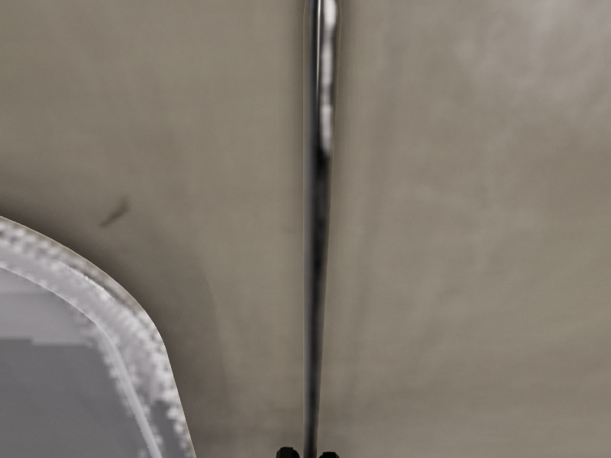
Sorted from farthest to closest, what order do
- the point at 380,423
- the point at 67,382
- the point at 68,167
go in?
the point at 380,423 → the point at 67,382 → the point at 68,167

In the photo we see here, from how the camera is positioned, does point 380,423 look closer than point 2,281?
No

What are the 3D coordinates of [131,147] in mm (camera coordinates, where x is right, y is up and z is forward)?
(-24, 12, 56)

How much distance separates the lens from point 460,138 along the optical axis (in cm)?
5.6

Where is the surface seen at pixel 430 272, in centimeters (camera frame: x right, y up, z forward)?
(2.2, -0.8, 7.3)

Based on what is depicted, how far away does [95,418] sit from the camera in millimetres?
100

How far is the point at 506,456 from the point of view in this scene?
0.12 metres

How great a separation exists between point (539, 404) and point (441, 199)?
0.246ft

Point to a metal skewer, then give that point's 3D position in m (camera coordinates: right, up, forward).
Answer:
[315,43], at (0.001, 0.012, 0.026)

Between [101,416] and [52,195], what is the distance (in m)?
0.06

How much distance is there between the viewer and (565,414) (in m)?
0.11

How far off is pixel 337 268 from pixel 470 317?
0.100 ft

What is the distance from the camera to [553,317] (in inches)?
3.21

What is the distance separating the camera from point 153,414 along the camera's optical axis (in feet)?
0.25

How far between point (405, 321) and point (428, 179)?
0.112 feet

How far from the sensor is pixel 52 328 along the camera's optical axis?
0.08m

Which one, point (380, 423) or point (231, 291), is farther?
point (380, 423)

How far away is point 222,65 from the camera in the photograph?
4.9 cm
